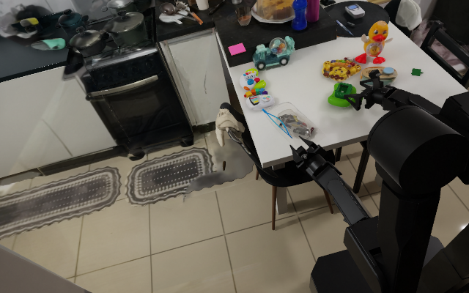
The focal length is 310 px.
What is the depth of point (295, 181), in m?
1.443
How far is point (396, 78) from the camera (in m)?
1.311
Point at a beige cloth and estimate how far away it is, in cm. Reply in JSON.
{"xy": [224, 121], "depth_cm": 126.7}
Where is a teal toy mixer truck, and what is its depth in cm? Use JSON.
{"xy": [281, 58], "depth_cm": 145.7}
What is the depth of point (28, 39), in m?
1.901
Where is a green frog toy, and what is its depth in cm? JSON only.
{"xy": [338, 100], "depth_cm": 122.8}
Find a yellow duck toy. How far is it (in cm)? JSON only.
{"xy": [370, 45], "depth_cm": 133.7}
